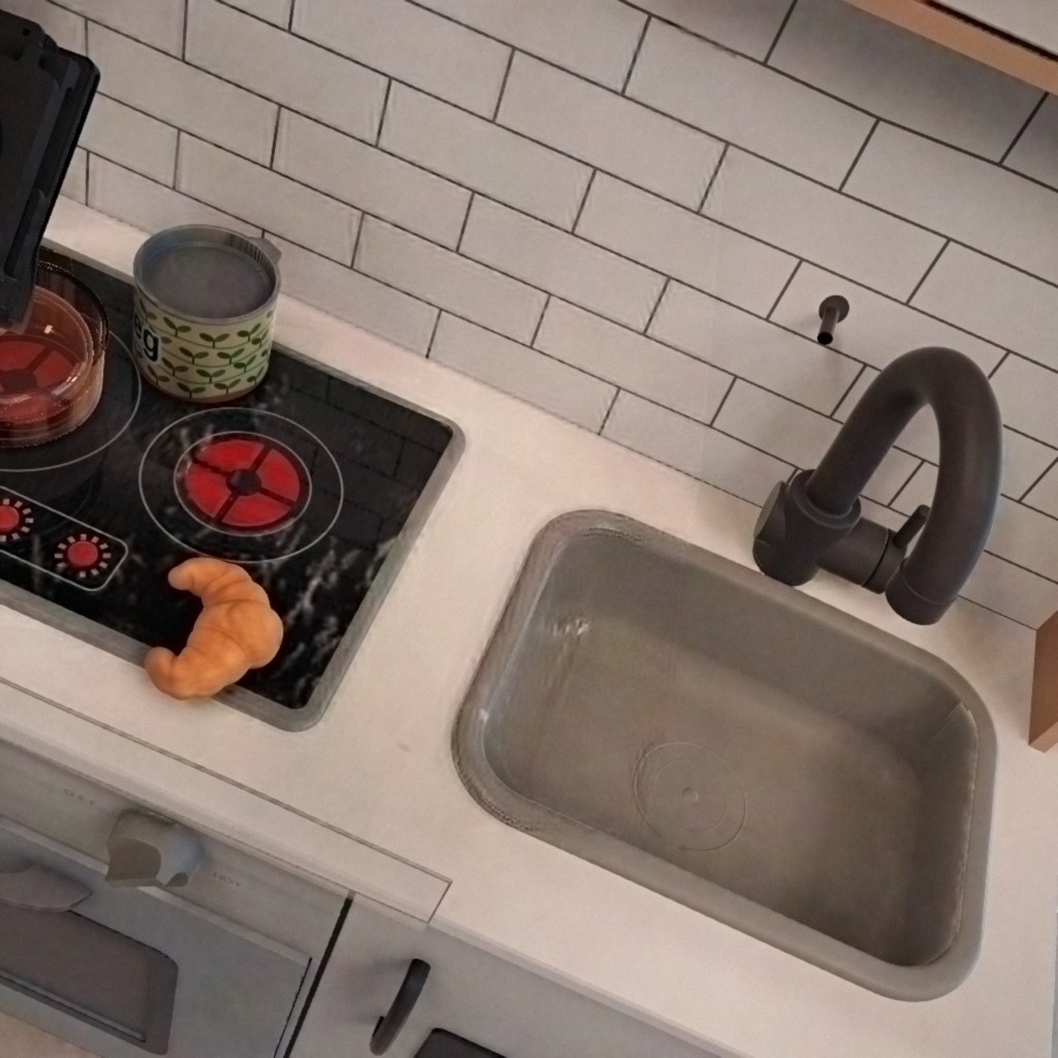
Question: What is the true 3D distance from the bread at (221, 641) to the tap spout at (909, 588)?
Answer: 27.2 centimeters.

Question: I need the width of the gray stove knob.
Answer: 2.9 centimeters.

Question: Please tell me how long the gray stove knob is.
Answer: 4.1 centimeters.

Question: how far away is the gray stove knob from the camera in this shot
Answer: 50.7 centimeters.

